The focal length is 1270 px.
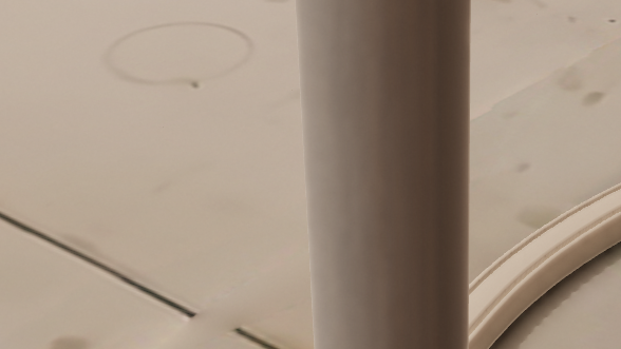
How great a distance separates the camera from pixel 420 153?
7.7 cm

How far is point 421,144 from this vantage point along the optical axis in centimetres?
7.7

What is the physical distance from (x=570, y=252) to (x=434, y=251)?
335mm

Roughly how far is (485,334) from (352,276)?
0.300 m

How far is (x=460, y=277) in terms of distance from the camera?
3.26 inches

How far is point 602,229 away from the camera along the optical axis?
1.360ft

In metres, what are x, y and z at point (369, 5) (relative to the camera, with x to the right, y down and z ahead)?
(0.003, -0.010, 0.073)

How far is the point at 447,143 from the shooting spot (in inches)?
3.05

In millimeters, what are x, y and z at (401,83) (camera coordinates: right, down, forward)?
(5, -5, 75)

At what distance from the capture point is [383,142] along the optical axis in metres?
0.076

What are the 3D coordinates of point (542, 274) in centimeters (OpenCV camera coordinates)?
(7.3, 3.2, 39.6)

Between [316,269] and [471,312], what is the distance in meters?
0.300

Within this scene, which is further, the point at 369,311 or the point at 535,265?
the point at 535,265

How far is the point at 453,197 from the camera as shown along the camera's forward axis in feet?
0.261

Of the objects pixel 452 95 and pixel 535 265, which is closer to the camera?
pixel 452 95

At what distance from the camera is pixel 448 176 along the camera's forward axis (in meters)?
0.079

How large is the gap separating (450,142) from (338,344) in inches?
0.62

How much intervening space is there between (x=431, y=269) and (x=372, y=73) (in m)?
0.014

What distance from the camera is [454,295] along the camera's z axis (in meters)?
0.083
